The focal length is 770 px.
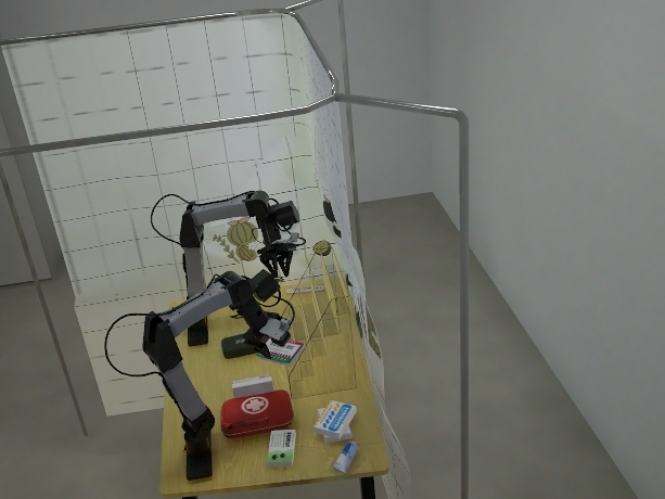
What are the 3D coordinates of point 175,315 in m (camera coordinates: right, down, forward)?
(-0.392, 0.164, 1.910)

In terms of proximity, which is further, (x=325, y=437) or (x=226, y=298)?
(x=325, y=437)

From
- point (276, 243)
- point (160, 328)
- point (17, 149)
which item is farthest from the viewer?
point (276, 243)

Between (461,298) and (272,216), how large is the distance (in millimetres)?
954

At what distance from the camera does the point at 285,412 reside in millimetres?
2196

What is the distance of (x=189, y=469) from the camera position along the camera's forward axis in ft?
6.807

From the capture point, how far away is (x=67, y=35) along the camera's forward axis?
2.352m

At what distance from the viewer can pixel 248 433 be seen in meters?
2.180

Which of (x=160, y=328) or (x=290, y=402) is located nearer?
(x=160, y=328)

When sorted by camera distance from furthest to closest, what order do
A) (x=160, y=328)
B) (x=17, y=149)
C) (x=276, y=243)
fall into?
(x=276, y=243), (x=160, y=328), (x=17, y=149)

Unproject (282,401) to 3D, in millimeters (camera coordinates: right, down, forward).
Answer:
(-146, 445, 2235)

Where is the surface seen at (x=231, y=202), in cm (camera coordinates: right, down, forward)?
(-31.7, -14.8, 240.9)

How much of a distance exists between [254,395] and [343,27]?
4.182 feet

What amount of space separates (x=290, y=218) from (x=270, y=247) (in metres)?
0.112

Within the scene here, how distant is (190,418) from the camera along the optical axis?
204.1 cm

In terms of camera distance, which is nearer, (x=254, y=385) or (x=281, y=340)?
(x=281, y=340)

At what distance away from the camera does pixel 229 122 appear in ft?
4.969

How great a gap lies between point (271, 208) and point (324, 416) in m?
0.677

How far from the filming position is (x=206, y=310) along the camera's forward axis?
1956mm

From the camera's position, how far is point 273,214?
245.2 cm

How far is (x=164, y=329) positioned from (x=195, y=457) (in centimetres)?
44.7

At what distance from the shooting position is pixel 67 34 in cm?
235.1

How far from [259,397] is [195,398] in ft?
0.900
